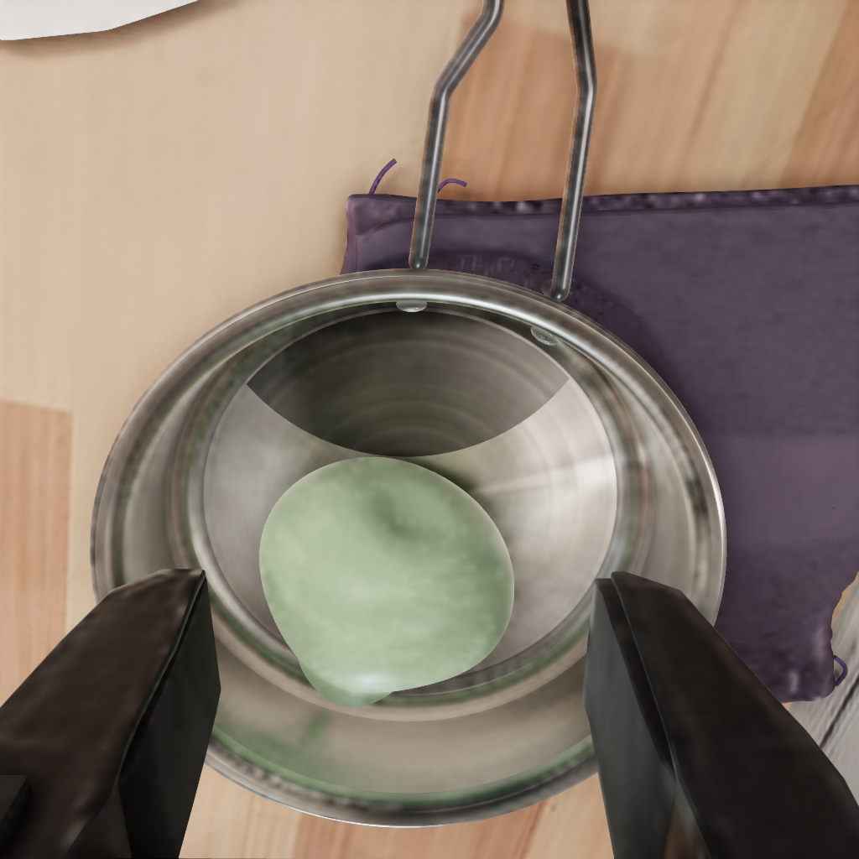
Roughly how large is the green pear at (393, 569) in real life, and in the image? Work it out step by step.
Real size ≈ 3.8 cm
Endpoints: (270, 611), (500, 534)
Size in the image = √((500 - 270)² + (611 - 534)²) = 243 px
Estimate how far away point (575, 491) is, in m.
0.148
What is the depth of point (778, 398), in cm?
14.0
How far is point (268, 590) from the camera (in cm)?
11.8
